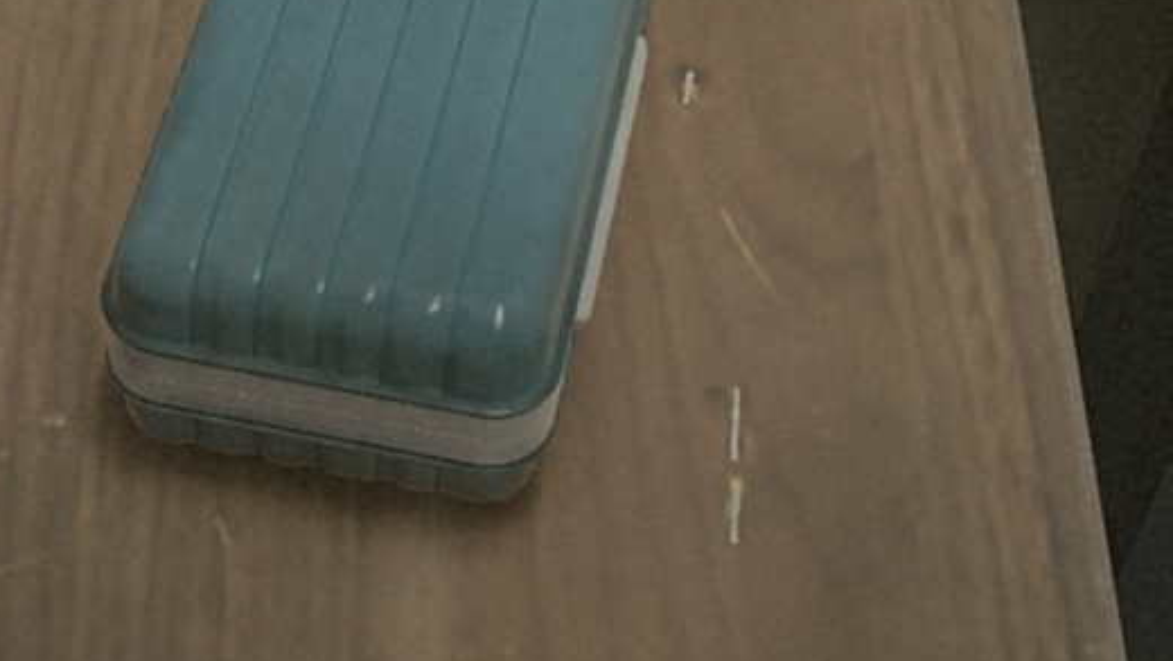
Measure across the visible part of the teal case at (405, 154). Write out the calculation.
Real span: about 7.6 cm
Edge pixels: (171, 96), (613, 206)
Span in the image = sqrt((613 - 171)^2 + (206 - 96)^2) = 455 px
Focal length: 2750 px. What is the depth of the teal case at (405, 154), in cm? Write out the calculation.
Depth = focal length * real span / span in the image = 2750 * 7.6 / 455 = 45.9 cm
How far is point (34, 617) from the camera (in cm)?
43.8
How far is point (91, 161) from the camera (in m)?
0.497
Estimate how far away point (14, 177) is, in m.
0.494
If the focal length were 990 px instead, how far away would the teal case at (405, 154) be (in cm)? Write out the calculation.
Depth = focal length * real span / span in the image = 990 * 7.6 / 455 = 16.5 cm
